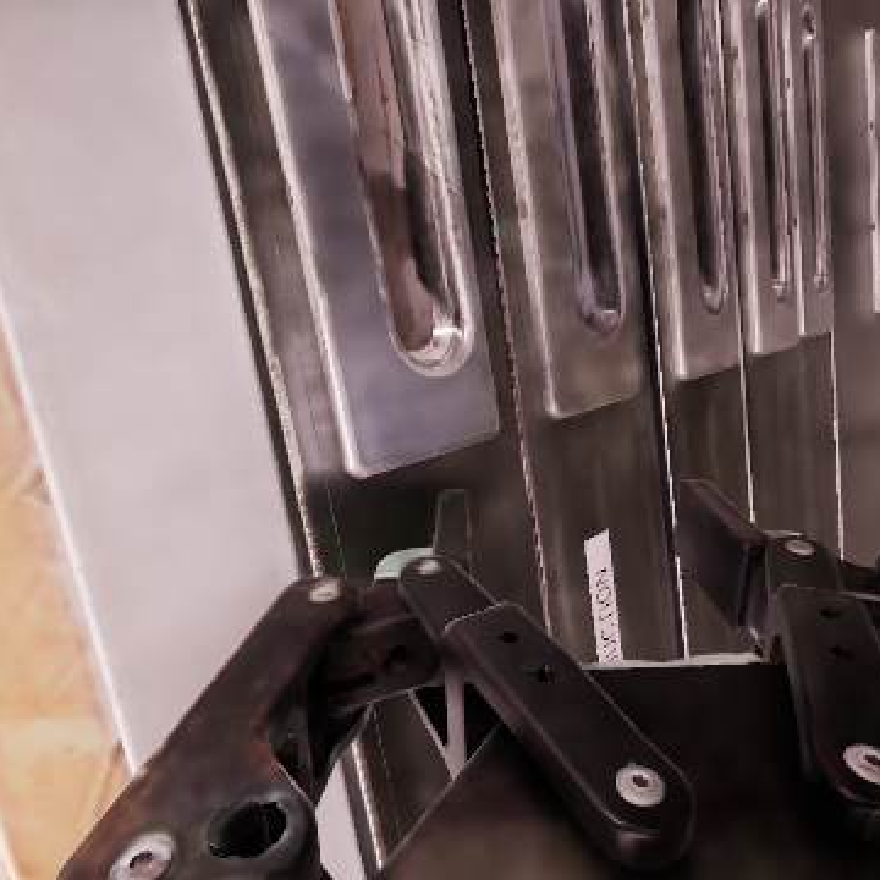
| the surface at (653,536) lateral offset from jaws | 2in to the right |
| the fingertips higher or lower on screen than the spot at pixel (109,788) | higher |
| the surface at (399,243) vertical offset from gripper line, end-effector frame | 3in up |
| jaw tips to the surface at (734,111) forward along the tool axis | 6in |
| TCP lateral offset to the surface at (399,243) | 2in to the left |
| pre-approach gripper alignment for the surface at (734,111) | 4in to the right; 5in up |
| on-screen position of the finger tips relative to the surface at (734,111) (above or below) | below |
